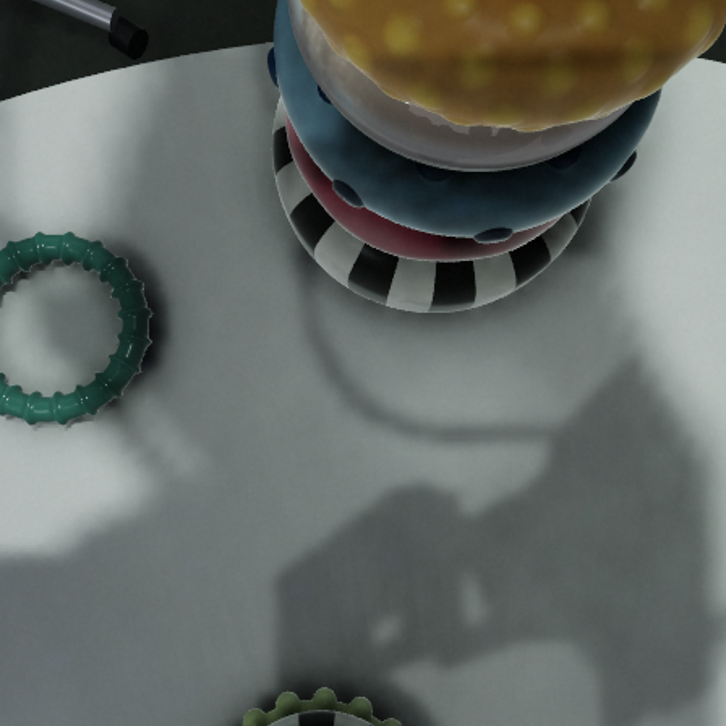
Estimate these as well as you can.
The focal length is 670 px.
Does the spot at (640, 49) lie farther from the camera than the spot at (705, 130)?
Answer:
No.
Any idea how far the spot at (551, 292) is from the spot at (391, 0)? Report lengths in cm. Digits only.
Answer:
13.7
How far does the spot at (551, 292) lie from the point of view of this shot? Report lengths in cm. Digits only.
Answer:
22.6
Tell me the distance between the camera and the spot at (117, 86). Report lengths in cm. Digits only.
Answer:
23.5
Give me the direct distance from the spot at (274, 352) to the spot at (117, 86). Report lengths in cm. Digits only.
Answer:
10.9
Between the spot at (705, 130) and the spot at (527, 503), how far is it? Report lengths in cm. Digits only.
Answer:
14.4
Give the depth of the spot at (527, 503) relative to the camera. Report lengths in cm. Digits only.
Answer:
21.3
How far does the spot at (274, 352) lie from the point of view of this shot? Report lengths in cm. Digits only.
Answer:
21.9
